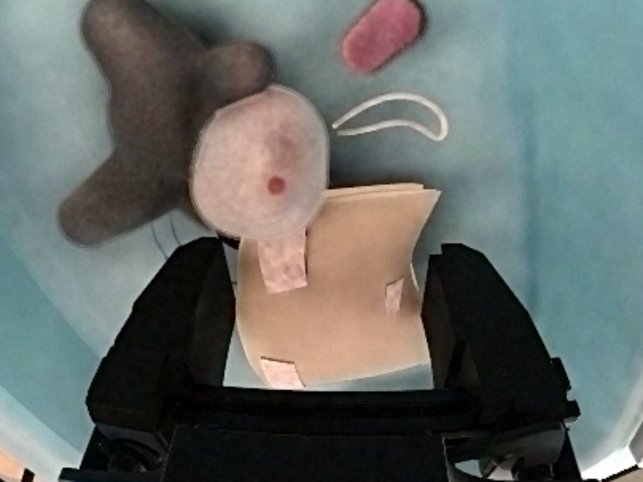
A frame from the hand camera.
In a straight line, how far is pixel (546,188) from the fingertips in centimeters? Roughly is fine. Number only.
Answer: 6
